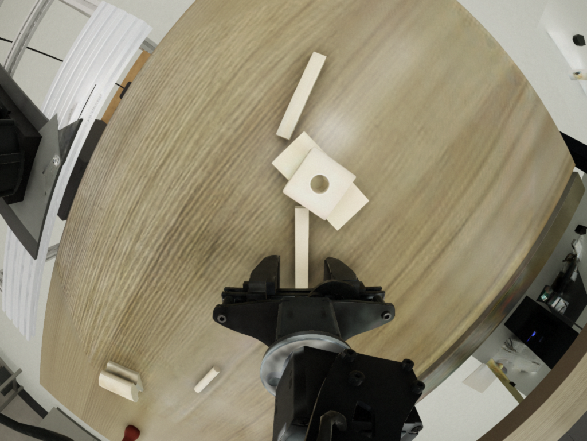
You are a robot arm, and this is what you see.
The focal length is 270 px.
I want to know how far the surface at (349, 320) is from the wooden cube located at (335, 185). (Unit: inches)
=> 3 in
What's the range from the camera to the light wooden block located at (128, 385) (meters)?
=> 0.23 m
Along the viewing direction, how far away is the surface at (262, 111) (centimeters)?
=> 19 cm
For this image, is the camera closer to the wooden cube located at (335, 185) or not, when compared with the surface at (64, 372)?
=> Yes
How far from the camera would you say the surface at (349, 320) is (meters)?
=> 0.14 m
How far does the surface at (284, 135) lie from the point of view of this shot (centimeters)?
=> 19 cm
